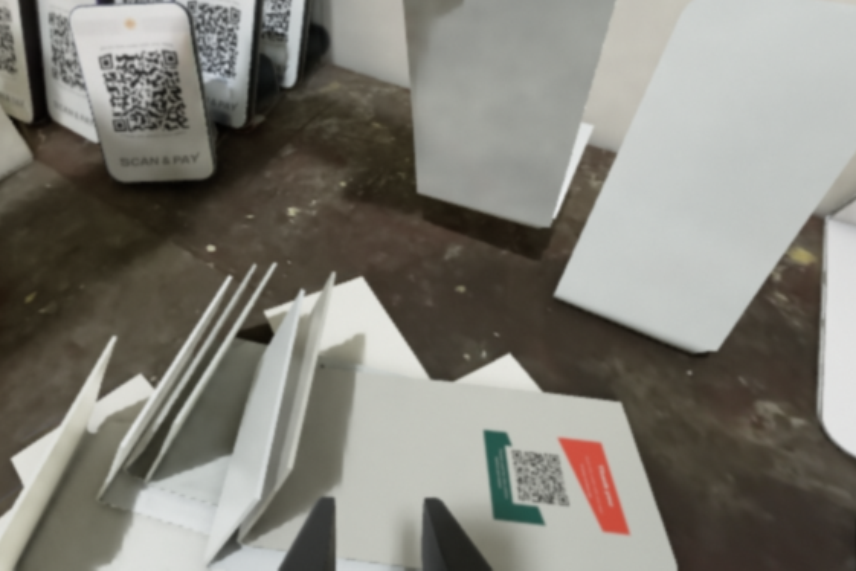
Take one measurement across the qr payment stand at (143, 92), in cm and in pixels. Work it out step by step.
Real span ~ 10.3 cm
Opposite edges: (90, 103), (202, 80)
Span in pixels = sqrt((202 - 90)**2 + (103 - 80)**2) = 114 px
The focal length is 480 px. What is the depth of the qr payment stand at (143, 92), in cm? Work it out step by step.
Distance from the camera = focal length * real span / span in pixels = 480 * 10.3 / 114 = 43.4 cm
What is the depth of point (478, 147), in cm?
30.1
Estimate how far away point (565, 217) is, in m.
0.406
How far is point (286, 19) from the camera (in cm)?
52.1
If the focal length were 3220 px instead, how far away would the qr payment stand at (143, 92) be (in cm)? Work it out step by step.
Distance from the camera = focal length * real span / span in pixels = 3220 * 10.3 / 114 = 290.9 cm
